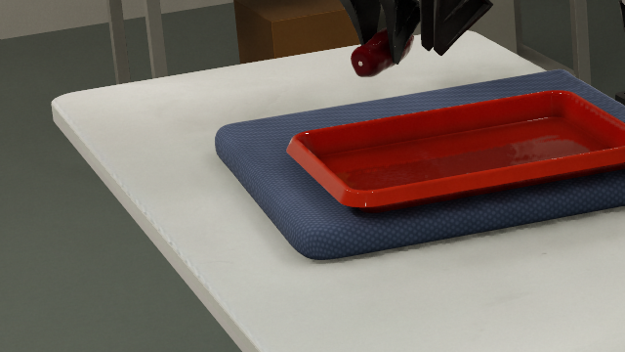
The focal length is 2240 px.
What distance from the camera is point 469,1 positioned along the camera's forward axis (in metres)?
2.444

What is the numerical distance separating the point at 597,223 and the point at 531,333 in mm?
301

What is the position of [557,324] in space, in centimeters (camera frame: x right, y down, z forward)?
(22.1, 13.4, 202.6)

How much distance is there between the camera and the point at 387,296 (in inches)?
83.94

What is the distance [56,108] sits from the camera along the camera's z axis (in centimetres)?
290.7

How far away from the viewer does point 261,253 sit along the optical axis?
2.284 m

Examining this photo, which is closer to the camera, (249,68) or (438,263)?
(438,263)

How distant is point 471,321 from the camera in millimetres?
2052

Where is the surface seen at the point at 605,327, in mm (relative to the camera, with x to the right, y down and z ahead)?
(263, 135, 2008)

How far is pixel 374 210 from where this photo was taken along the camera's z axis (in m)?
2.255

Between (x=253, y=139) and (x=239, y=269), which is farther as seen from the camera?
(x=253, y=139)

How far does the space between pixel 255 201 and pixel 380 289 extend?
0.335m

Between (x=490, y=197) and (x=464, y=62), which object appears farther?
(x=464, y=62)

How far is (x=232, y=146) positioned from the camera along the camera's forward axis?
2552mm

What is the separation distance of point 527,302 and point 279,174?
0.427 meters

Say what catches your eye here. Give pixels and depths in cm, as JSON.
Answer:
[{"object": "red pepper", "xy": [377, 59], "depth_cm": 271.7}, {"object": "red tray", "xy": [482, 141], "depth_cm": 246.1}]

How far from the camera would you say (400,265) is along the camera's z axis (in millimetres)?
2212

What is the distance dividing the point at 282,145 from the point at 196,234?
0.209 meters
